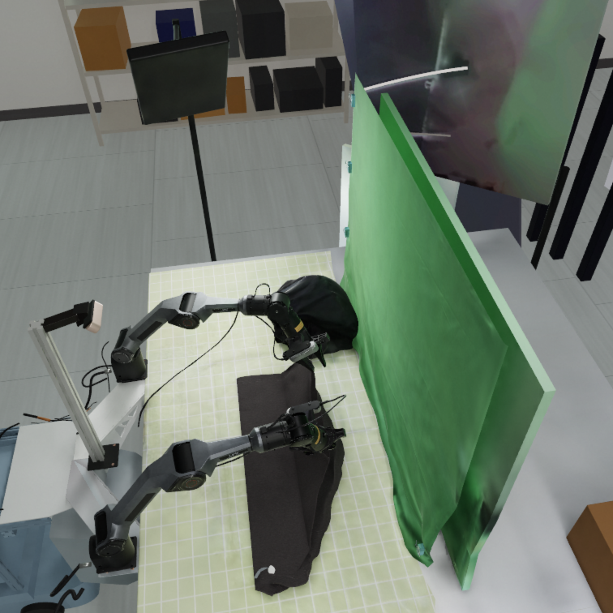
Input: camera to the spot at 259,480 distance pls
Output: 1.63 m
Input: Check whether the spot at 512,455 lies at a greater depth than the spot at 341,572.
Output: no
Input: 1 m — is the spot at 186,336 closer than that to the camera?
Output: no
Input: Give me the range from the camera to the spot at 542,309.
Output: 2.09 m
